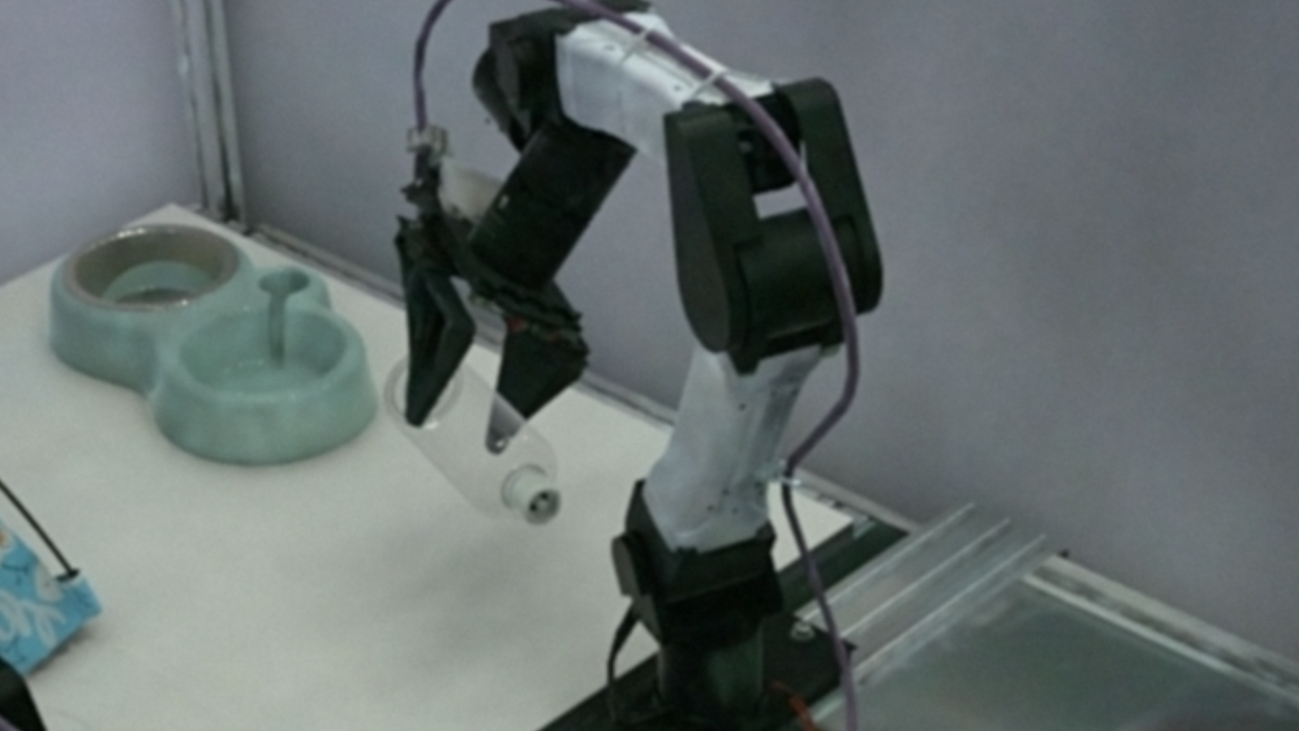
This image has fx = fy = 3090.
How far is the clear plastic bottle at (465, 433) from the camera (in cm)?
186.1
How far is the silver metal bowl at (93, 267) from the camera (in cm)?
233.5
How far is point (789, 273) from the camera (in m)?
1.596
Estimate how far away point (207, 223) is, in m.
2.475
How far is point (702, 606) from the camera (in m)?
1.851
